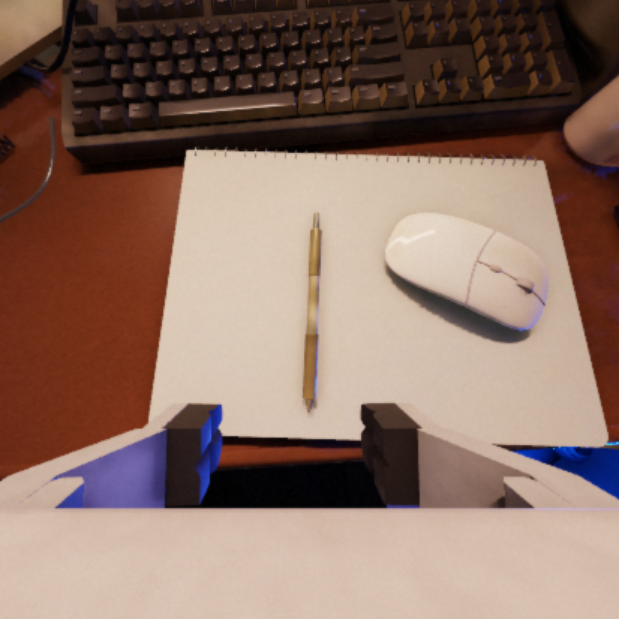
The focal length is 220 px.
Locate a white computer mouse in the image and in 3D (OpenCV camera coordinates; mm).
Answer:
[430,264], at (79, -34, 159)

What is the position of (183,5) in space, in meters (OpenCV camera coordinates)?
(-0.113, -0.270, 0.160)

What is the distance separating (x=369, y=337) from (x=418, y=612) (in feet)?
0.496

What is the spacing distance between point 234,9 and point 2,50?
0.733ft

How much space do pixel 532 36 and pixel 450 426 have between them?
33.1 cm

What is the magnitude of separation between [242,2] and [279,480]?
2.040 feet

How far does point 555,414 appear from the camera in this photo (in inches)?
6.79

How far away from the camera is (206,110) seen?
16.1 cm

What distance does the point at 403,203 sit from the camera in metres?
0.181

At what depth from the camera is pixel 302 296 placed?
16.4cm

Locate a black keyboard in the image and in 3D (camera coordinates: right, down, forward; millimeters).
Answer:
(498,20), at (162, -258, 192)

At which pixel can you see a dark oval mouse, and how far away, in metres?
(598, 57), 0.195 metres

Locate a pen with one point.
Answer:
(309,363)

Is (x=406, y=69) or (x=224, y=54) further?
(x=406, y=69)

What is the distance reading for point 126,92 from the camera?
0.153 meters

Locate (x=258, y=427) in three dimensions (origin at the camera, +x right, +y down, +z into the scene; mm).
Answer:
(-37, 74, 150)

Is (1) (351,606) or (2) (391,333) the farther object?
(2) (391,333)

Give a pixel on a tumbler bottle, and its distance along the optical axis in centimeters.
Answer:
[618, 126], 19.0 centimeters

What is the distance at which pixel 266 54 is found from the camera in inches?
6.74

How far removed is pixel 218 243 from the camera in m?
0.162

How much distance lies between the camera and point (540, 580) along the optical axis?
2.0 centimetres
